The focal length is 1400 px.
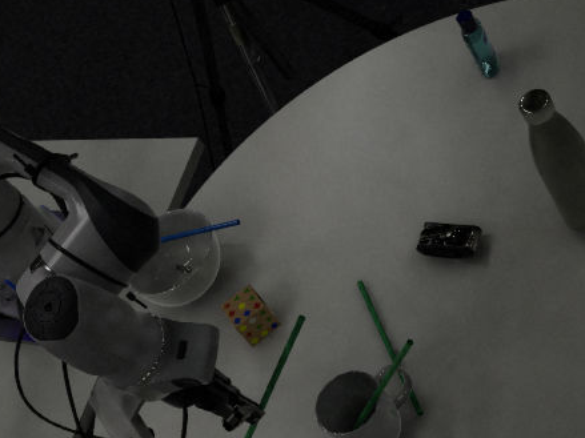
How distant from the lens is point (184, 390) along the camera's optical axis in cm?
153.5

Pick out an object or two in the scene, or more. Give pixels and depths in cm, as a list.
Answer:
- small teal bottle [484,51]: 205.1 cm
- patterned cube [260,316]: 197.1 cm

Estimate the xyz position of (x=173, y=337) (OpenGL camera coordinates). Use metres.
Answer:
(-0.128, -0.128, -1.502)

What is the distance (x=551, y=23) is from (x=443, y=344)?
1.823 ft

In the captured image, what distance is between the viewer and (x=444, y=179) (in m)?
2.02

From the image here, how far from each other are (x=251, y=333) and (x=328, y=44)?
1591mm

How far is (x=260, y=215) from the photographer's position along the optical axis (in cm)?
214.8

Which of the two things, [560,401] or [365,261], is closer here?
[560,401]

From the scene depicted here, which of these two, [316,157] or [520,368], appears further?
[316,157]

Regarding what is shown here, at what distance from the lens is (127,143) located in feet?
7.88

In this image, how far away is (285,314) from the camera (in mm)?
2008

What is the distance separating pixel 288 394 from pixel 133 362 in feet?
1.60

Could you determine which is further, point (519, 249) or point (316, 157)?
point (316, 157)

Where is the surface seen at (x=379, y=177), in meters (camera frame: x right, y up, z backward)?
(0.129, 0.061, -2.080)

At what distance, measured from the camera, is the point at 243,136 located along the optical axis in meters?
3.40

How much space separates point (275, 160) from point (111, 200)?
2.398ft

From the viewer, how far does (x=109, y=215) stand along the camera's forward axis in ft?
4.87

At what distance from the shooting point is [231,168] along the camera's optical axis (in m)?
2.24
